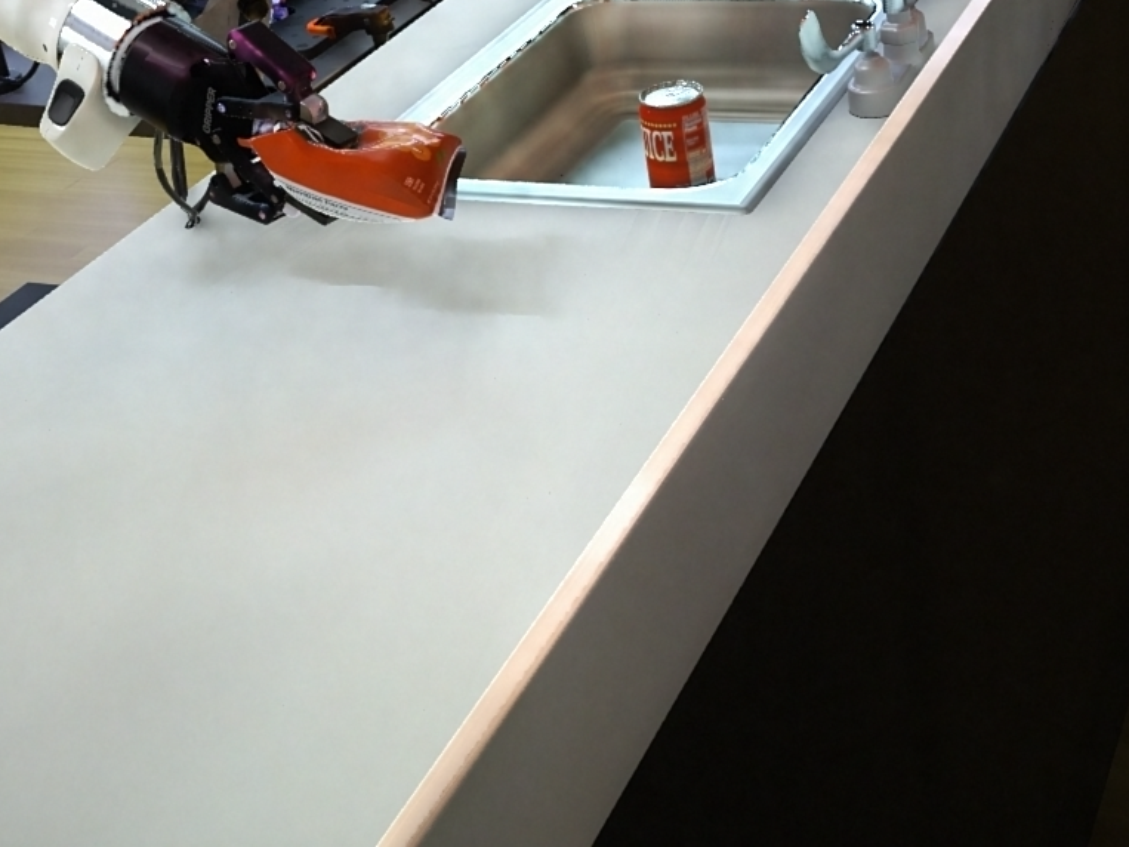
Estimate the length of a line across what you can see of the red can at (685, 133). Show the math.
Real span ≈ 5.5 cm
Opposite edges: (644, 139), (710, 131)
Span in pixels = sqrt((710 - 644)^2 + (139 - 131)^2) = 66 px
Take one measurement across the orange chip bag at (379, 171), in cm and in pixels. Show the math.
Real span ≈ 13.3 cm
Opposite edges: (266, 168), (459, 174)
Span in pixels = sqrt((459 - 266)^2 + (174 - 168)^2) = 193 px
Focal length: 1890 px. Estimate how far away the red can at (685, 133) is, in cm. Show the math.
Distance from the camera = focal length * real span / span in pixels = 1890 * 5.5 / 66 = 157.5 cm
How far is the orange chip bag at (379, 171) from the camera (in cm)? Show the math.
Distance from the camera = focal length * real span / span in pixels = 1890 * 13.3 / 193 = 130.2 cm
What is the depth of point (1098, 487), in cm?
182.8
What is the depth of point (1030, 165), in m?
1.467
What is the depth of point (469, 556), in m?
1.002
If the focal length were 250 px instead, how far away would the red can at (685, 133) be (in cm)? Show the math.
Distance from the camera = focal length * real span / span in pixels = 250 * 5.5 / 66 = 20.8 cm
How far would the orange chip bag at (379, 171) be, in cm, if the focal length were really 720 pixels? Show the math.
Distance from the camera = focal length * real span / span in pixels = 720 * 13.3 / 193 = 49.6 cm
